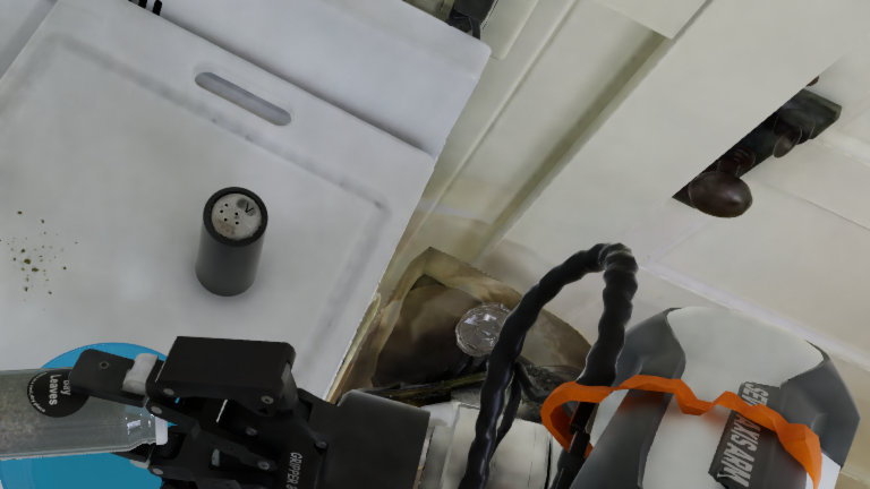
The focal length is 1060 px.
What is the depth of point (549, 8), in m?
0.739
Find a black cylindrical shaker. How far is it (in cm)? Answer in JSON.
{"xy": [231, 211], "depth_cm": 62.4}
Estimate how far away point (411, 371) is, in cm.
94.2
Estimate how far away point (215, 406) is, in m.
0.502
